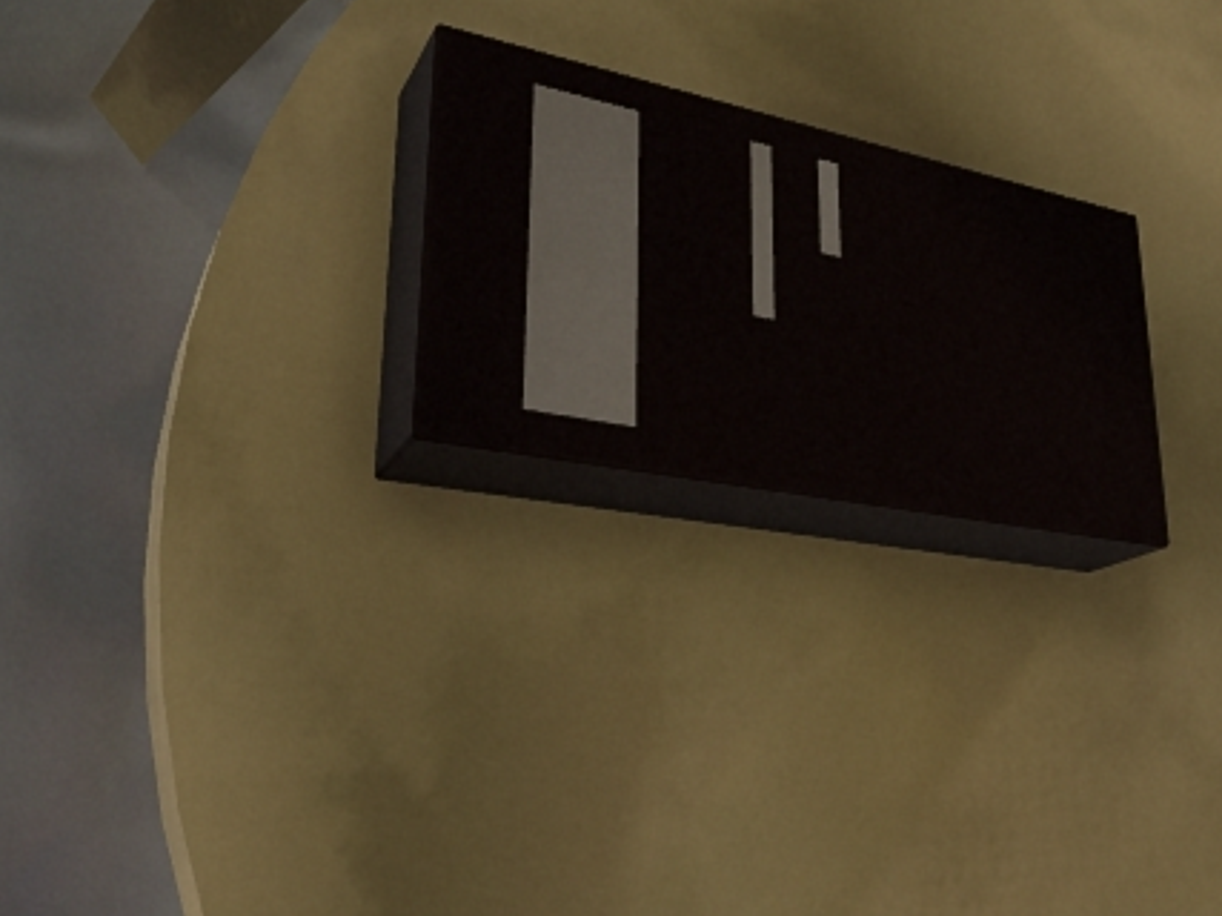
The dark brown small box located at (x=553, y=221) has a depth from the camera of 9 inches.
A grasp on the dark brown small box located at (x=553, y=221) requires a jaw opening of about 3 inches.
